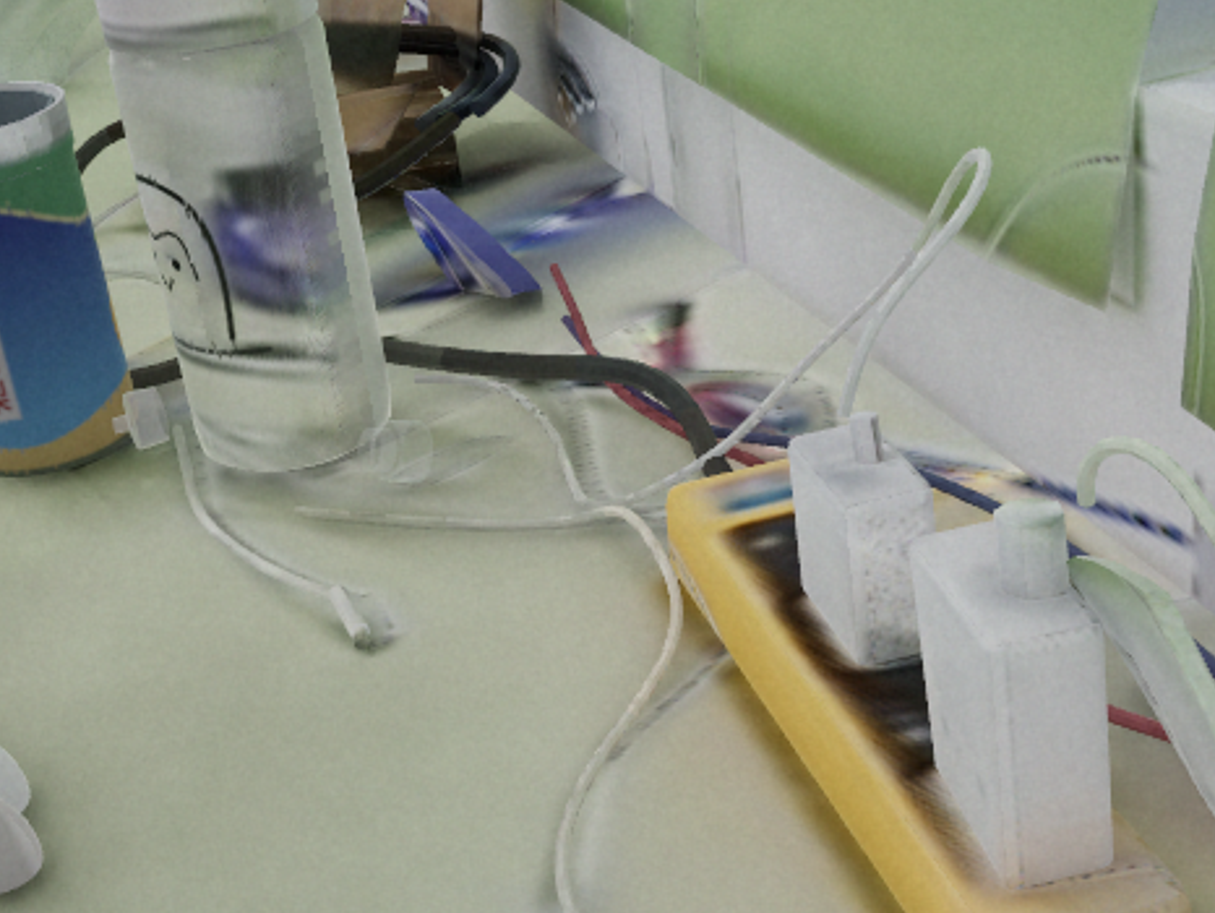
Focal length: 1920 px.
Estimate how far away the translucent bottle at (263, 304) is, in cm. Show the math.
Actual size: about 13.9 cm
Endpoints: (216, 47), (294, 469)
Size in the image = sqrt((294 - 216)^2 + (469 - 47)^2) = 429 px
Distance = focal length * actual size / size in the image = 1920 * 13.9 / 429 = 62.2 cm
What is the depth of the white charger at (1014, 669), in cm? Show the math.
Actual size: about 7.3 cm
Endpoints: (995, 511), (1041, 883)
Size in the image = sqrt((1041 - 995)^2 + (883 - 511)^2) = 375 px
Distance = focal length * actual size / size in the image = 1920 * 7.3 / 375 = 37.4 cm
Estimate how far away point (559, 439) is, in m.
0.619
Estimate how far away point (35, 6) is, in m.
1.144
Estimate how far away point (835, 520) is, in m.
0.424
